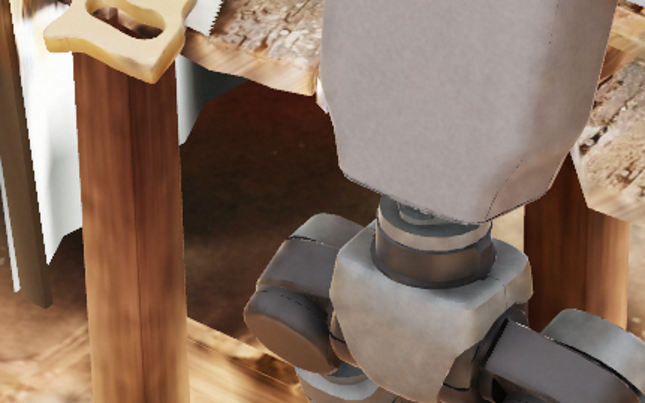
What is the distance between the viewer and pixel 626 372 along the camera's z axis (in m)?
3.433

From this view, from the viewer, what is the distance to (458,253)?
3.400 meters

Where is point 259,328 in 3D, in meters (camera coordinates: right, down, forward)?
(-0.049, 0.099, 3.560)

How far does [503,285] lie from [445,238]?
0.064 m

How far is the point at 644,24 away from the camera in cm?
360.0

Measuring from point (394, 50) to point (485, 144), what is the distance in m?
0.097

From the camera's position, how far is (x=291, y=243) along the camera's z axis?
11.653ft

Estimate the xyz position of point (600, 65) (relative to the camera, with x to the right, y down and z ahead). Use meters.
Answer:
(0.204, -0.100, 3.339)

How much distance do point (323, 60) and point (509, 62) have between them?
171 mm

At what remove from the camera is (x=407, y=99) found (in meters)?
3.328

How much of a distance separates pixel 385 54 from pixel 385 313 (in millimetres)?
216

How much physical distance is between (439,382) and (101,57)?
1.296 ft

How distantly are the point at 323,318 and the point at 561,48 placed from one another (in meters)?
0.359

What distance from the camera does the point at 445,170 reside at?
332.8cm

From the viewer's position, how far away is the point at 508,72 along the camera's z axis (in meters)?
3.268

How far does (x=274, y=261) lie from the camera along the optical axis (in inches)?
139.83

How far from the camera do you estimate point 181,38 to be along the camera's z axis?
11.826 ft

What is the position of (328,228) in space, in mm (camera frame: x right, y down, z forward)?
(5, 21, 3555)
